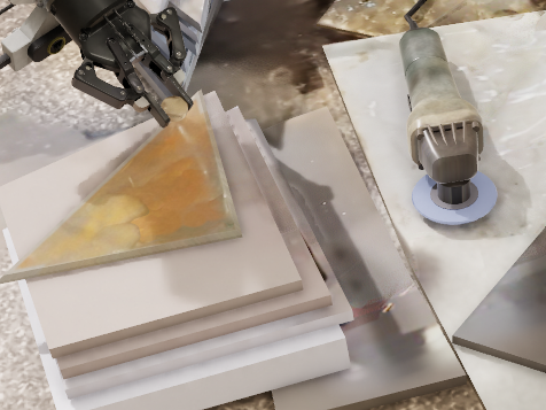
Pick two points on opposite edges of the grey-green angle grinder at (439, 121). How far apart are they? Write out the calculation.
Actual size ≈ 8.5 cm
Edge pixels: (406, 125), (481, 118)
Apparent size = sqrt((481 - 406)^2 + (125 - 118)^2) = 75 px
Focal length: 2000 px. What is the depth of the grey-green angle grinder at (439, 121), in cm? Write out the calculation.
Distance from the camera = focal length * actual size / apparent size = 2000 * 8.5 / 75 = 226.7 cm
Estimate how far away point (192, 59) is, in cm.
239.8
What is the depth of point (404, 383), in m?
2.10
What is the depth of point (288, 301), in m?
2.07
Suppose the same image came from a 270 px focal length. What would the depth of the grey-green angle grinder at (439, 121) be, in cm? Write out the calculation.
Distance from the camera = focal length * actual size / apparent size = 270 * 8.5 / 75 = 30.6 cm
